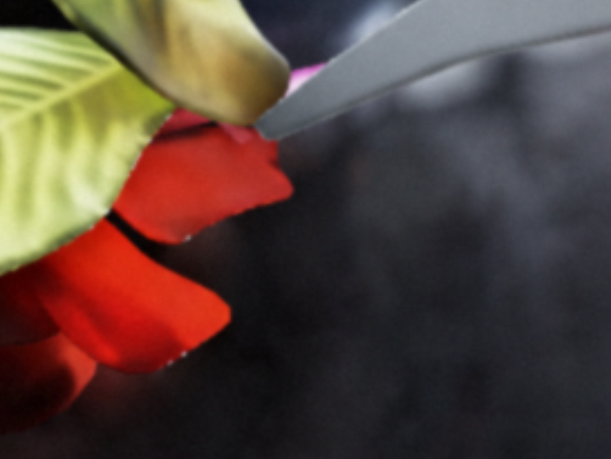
* **distance to pixel (x=316, y=128) minus distance to the light green leaf at pixel (x=14, y=126) (cm):** 6.6
* **depth at pixel (x=247, y=175) (cm):** 17.7
* **range the light green leaf at pixel (x=14, y=126) to pixel (x=110, y=126) (cm):** 1.8
* **pixel (x=32, y=395) camera range (cm):** 15.2
* **pixel (x=267, y=198) depth value (cm):** 17.4
* **pixel (x=110, y=126) distance from viewpoint (cm):** 15.7
